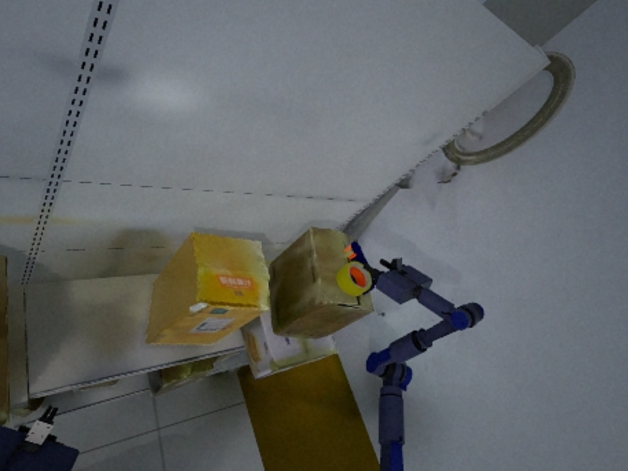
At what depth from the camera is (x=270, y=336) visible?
1302 millimetres

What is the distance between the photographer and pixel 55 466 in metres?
0.689

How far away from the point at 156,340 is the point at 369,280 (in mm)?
647

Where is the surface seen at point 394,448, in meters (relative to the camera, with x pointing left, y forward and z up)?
(-0.219, 1.074, -0.577)

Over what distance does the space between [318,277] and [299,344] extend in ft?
1.026

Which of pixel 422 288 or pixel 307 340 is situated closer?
pixel 422 288

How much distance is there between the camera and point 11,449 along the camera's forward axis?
2.207 feet

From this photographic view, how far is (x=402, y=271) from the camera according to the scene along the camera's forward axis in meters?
1.092

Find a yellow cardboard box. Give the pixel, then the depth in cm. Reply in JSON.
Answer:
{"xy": [215, 296], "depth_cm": 102.1}

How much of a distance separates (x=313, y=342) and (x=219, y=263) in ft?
1.632

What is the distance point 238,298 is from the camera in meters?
1.057

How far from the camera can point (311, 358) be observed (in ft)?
4.413

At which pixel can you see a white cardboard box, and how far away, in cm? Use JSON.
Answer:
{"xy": [296, 353], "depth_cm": 132.5}

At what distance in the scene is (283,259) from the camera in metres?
1.343

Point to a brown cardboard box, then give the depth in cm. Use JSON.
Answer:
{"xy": [307, 266], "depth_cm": 121.5}

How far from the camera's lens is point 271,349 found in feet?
4.219

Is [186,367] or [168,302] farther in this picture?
[186,367]

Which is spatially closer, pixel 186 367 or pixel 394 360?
pixel 394 360

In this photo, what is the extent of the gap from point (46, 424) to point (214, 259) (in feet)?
1.563

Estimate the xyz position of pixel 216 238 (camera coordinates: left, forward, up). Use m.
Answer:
(0.263, 1.114, -0.012)
